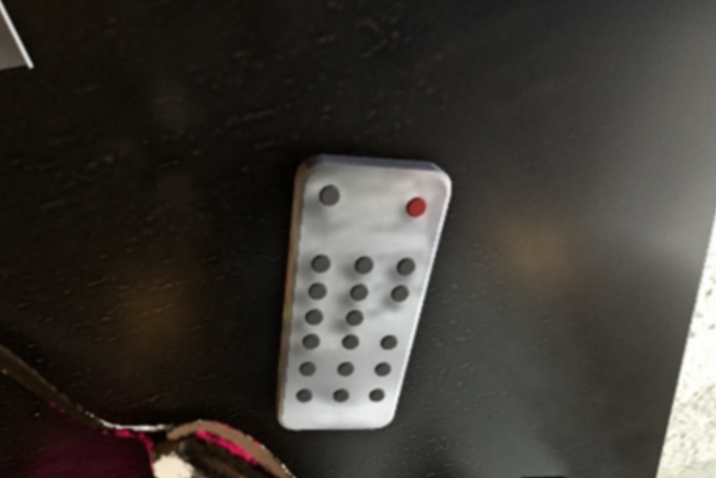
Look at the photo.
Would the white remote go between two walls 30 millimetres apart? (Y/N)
N

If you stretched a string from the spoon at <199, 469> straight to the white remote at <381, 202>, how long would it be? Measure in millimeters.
Looks like 128 millimetres.

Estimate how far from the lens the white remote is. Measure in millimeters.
I'd estimate 127 millimetres.

